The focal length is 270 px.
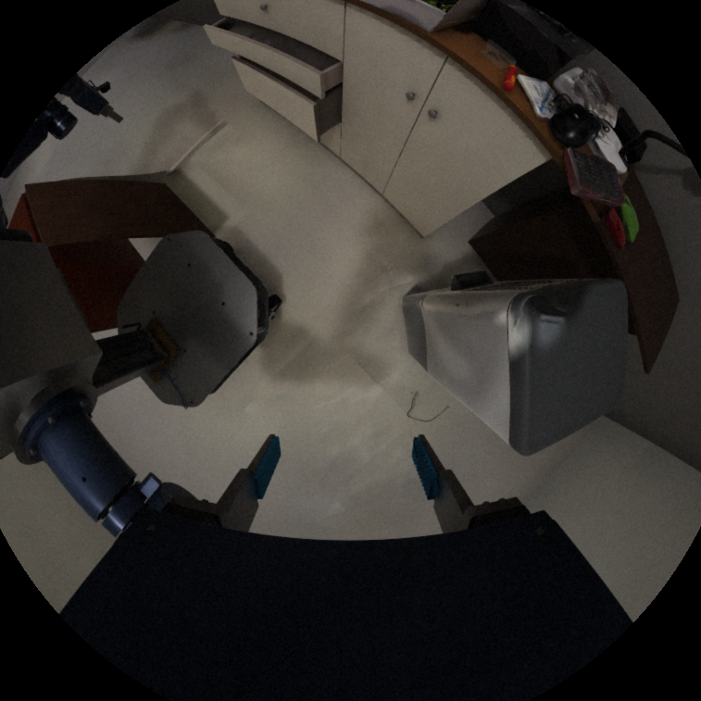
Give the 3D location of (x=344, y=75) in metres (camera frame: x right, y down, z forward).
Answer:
(-0.015, -0.774, 0.476)

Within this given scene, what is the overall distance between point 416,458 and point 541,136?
20.73 inches

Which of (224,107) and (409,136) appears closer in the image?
(409,136)

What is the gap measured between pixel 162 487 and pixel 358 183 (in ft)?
4.35

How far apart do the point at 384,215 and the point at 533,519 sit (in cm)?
129.0

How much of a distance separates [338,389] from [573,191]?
1197mm

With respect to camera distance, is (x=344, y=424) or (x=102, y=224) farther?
(x=344, y=424)

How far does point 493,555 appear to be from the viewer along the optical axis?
0.06 m

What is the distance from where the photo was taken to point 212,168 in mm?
1051

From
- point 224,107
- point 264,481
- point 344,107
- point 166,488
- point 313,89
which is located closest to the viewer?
point 264,481

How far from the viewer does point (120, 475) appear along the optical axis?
0.738ft

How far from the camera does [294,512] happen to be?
145.0cm

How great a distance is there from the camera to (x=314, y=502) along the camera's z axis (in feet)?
4.71

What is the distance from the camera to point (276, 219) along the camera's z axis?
113.2 centimetres

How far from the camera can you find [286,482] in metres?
1.40

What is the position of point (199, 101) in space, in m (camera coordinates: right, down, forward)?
(-0.902, -1.497, 0.936)

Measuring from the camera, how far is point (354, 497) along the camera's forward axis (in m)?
1.44
